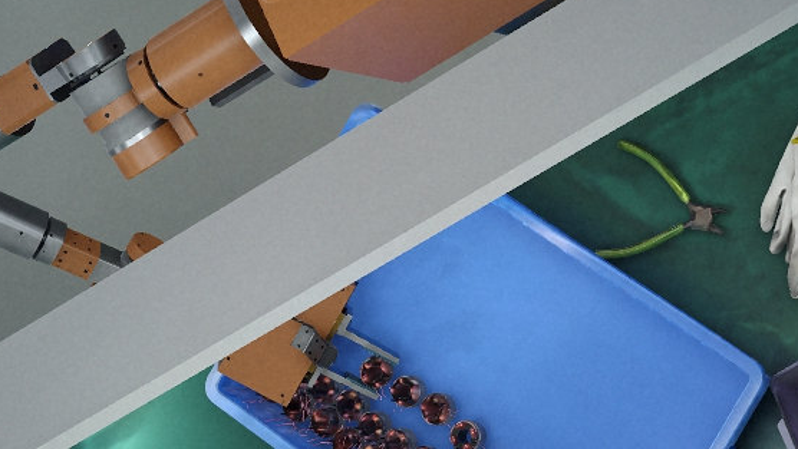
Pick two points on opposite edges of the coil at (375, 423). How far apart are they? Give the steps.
True span ≈ 3.9 cm
Edge pixels: (363, 440), (384, 412)
Span in pixels = √((384 − 363)² + (440 − 412)²) = 35 px
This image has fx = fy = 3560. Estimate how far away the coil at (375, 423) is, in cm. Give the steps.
Distance = focal length × true span / span in pixels = 3560 × 3.9 / 35 = 396.7 cm
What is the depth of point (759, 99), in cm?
379.6
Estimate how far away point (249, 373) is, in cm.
391.6
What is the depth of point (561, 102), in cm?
258.2
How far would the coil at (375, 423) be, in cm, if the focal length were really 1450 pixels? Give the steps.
Distance = focal length × true span / span in pixels = 1450 × 3.9 / 35 = 161.6 cm
